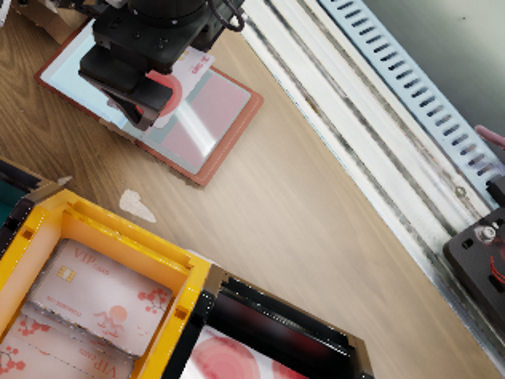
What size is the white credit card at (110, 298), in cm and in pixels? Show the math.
True span ≈ 8.5 cm
Edges: (51, 268), (158, 324)
Apparent span = √((158 - 51)² + (324 - 268)²) = 121 px
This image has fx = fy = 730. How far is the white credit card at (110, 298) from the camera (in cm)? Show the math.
Depth = focal length · true span / apparent span = 730 · 8.5 / 121 = 51.3 cm
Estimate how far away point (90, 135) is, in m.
0.60
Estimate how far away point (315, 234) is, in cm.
58.1
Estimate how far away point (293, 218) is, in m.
0.58
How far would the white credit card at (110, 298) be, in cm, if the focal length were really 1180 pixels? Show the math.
Depth = focal length · true span / apparent span = 1180 · 8.5 / 121 = 82.9 cm
